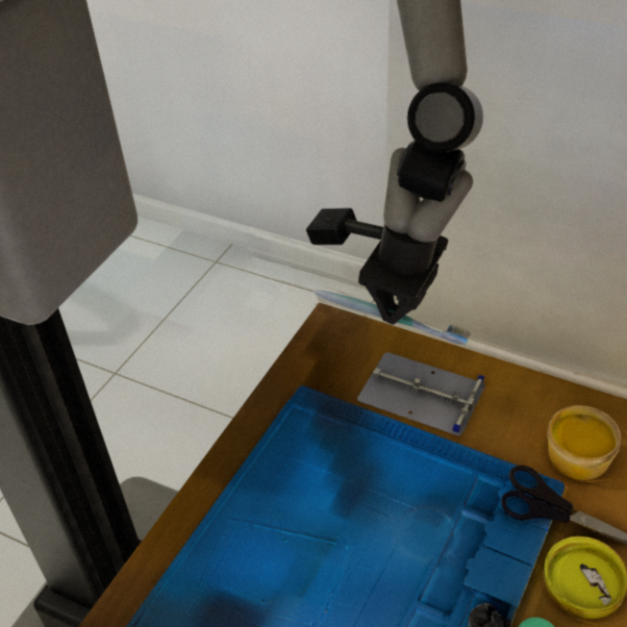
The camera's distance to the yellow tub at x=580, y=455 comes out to 85.1 cm.
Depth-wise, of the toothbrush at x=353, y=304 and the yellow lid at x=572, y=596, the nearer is the yellow lid.
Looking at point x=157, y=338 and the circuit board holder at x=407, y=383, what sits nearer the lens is the circuit board holder at x=407, y=383.
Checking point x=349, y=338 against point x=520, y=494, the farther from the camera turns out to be point x=349, y=338.
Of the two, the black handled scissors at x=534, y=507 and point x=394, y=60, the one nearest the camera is the black handled scissors at x=534, y=507.
